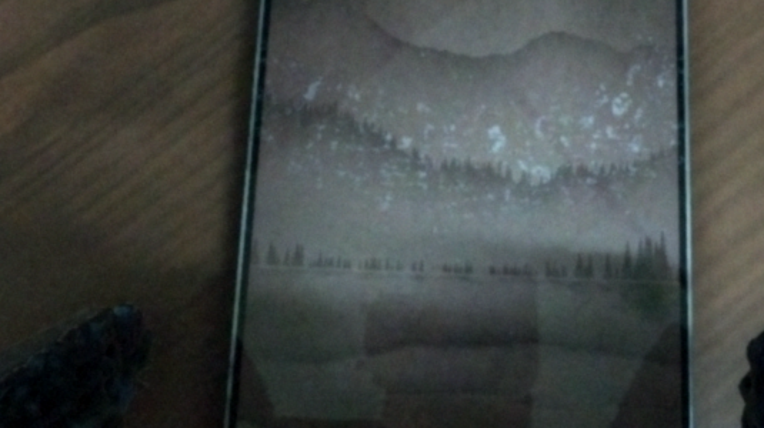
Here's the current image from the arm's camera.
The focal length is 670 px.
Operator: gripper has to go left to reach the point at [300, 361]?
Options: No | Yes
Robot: Yes
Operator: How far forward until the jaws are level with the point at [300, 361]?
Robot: 0.6 centimeters
